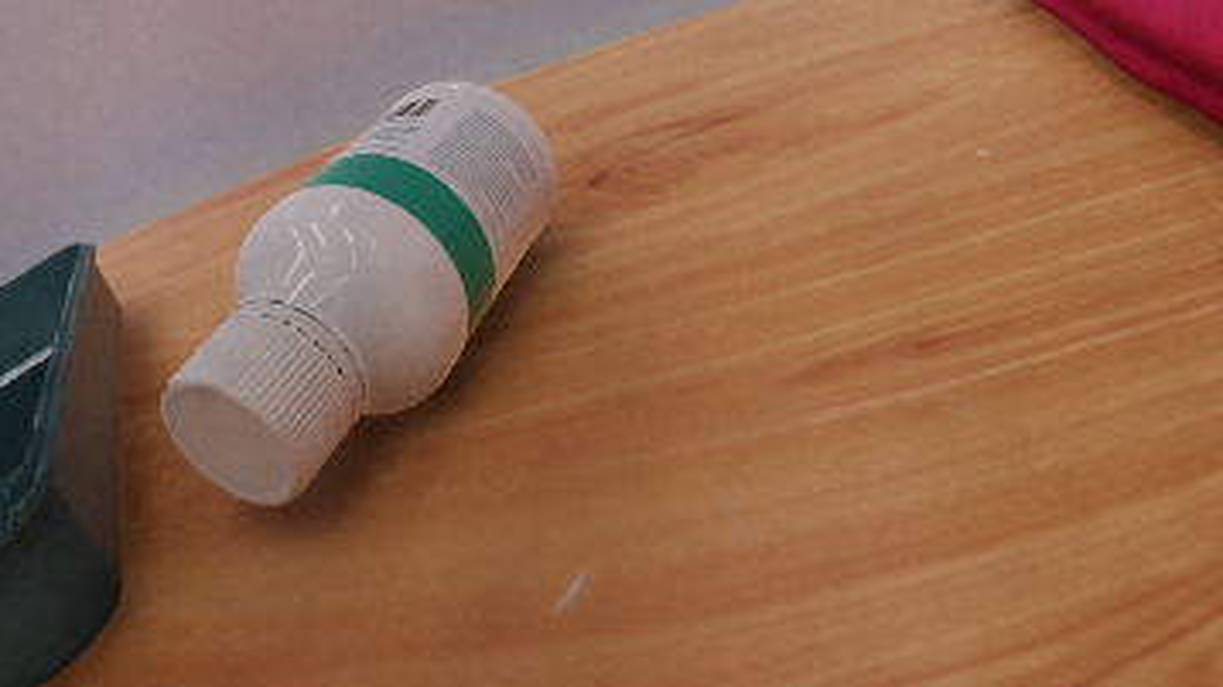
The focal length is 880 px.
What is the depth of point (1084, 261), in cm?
11.8
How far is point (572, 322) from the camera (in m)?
0.169
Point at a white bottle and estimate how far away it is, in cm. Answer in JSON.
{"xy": [397, 299], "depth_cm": 14.3}
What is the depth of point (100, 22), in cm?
41.6
